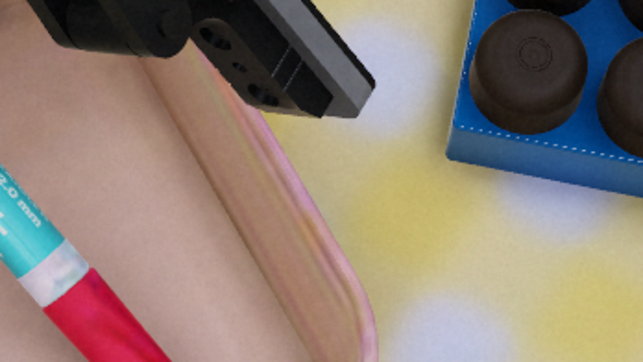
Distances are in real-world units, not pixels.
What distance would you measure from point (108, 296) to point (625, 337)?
0.434 feet

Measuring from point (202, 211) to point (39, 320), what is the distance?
49 millimetres

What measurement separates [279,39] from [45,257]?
23.5cm

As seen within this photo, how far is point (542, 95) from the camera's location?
90.5 cm

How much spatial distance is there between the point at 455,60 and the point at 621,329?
8.2 centimetres

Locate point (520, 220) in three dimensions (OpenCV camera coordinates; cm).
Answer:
(5.0, 1.0, 93.3)

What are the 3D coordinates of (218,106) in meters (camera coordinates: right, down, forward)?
(-0.025, -0.018, 0.895)

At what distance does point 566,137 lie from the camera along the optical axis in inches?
36.17

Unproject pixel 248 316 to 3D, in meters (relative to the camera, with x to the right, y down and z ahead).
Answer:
(-0.018, 0.033, 0.913)

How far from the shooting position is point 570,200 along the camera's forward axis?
0.936 meters

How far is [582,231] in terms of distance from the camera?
933mm

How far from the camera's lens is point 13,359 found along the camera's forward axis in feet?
2.970

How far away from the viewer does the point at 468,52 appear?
36.44 inches

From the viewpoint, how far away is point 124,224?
3.018 ft

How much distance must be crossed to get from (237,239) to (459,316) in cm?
5.8

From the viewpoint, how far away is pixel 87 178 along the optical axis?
924mm

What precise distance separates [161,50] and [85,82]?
0.999 feet

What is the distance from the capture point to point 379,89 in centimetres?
94.3
